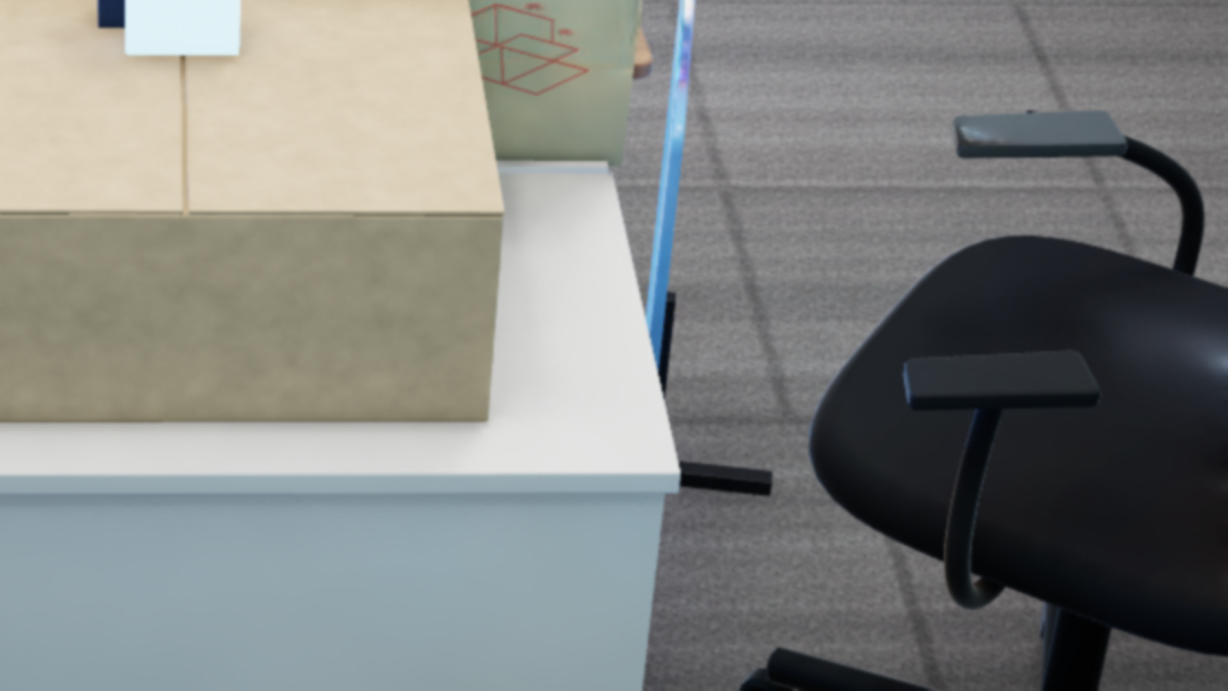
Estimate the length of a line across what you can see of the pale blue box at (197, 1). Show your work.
Real size ≈ 9.5 cm
Edges: (126, 1), (240, 1)
Size in the image = 240 − 126 = 114 px
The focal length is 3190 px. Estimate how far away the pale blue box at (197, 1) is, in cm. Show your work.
Distance = focal length × real size ÷ size in the image = 3190 × 9.5 ÷ 114 = 265.8 cm
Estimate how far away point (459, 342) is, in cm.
256.7
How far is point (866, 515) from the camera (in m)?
2.79
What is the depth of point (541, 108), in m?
2.91
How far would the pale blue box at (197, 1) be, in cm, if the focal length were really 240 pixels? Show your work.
Distance = focal length × real size ÷ size in the image = 240 × 9.5 ÷ 114 = 20.0 cm
